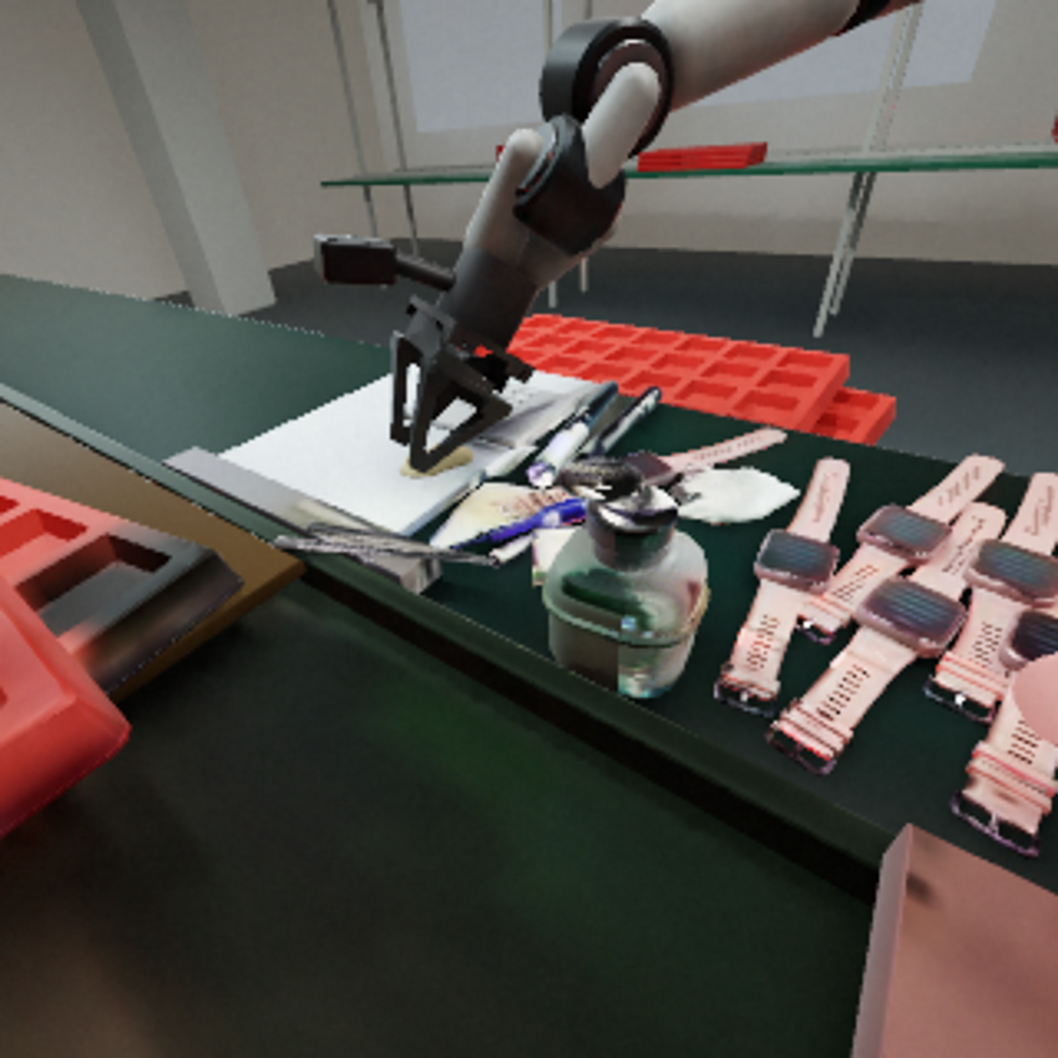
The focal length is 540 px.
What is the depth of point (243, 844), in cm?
21.3
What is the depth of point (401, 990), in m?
0.173
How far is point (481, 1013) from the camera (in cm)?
16.7
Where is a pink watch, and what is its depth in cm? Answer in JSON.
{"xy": [805, 563], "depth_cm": 30.1}
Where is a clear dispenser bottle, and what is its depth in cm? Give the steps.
Location: (652, 610)
Endpoints: (549, 577), (697, 630)
Apparent size = √((697 - 549)² + (630 - 577)²) = 157 px
Physical size ≈ 6.7 cm
Distance = focal length × physical size / apparent size = 540 × 6.7 / 157 = 23.0 cm
